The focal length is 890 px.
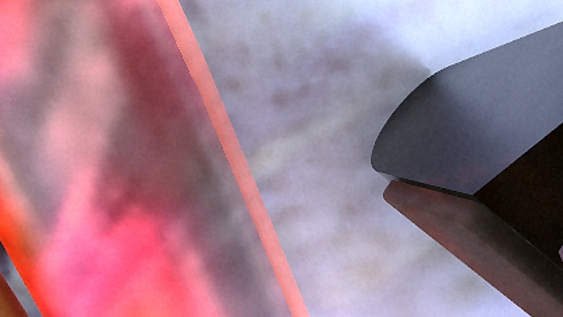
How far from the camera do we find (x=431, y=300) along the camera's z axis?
13.7 centimetres

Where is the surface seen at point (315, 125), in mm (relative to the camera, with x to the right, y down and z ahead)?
(4, -4, 115)

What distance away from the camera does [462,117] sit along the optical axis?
0.096 metres

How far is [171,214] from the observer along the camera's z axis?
3.97 inches

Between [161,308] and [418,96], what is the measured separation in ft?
0.134

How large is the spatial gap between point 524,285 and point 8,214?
2.22 inches

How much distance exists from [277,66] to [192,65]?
17 millimetres

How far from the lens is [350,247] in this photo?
0.423 ft

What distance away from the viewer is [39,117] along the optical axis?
9.3cm

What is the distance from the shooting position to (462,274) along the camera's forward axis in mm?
134

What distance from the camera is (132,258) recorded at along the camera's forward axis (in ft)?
0.341

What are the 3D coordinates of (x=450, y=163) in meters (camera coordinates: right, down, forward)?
(0.017, 0.000, 0.092)

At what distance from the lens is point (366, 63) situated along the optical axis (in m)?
0.110

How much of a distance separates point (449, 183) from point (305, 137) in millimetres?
31

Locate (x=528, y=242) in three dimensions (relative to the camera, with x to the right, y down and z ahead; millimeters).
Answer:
(23, 8, 86)

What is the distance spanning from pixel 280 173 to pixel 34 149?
37 millimetres

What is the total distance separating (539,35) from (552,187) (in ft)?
0.062

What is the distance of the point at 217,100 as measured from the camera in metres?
0.102
